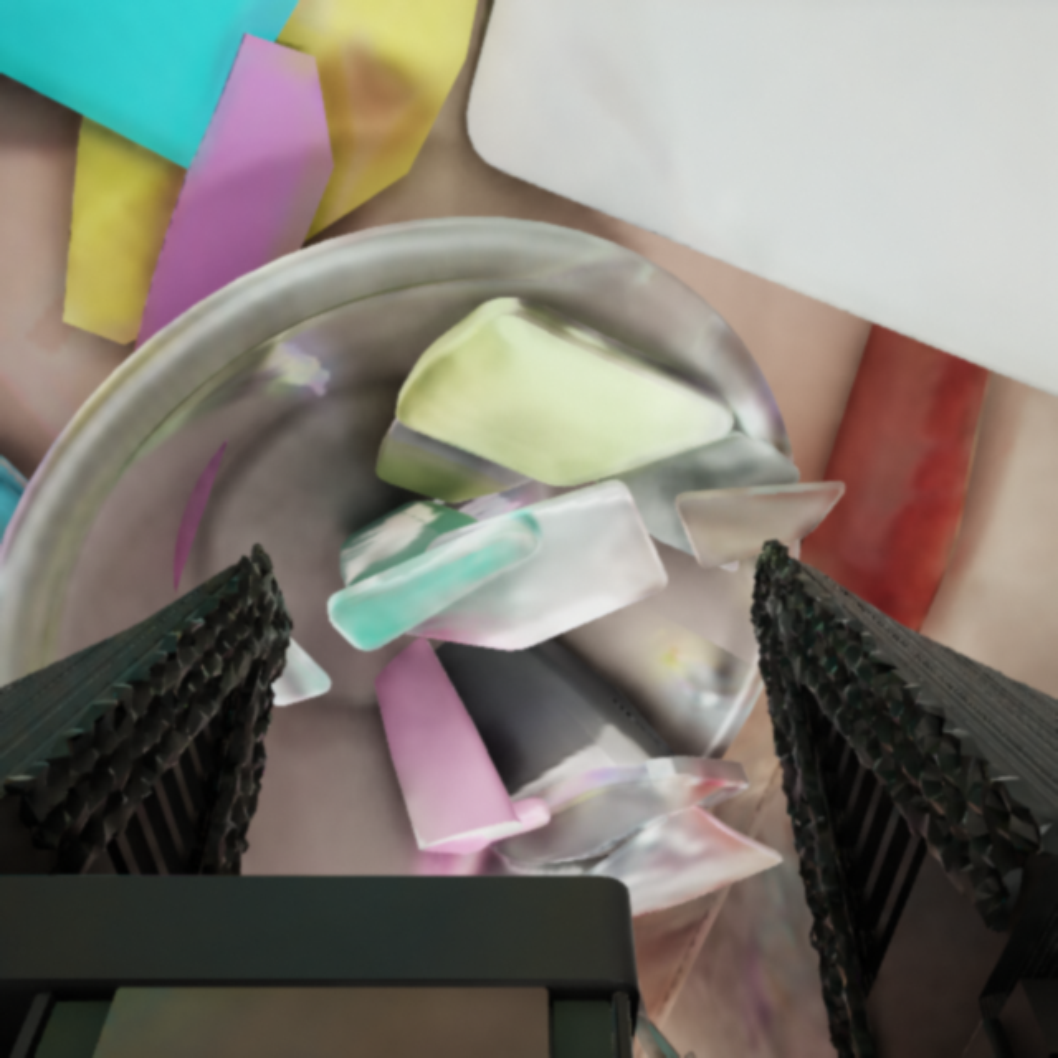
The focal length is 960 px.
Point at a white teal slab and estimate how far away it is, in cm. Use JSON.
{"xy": [476, 597], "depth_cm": 19.8}
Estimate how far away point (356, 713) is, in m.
0.24
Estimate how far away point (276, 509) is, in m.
0.21
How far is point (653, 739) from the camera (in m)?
0.23
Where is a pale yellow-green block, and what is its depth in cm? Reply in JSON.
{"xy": [526, 356], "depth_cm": 17.7}
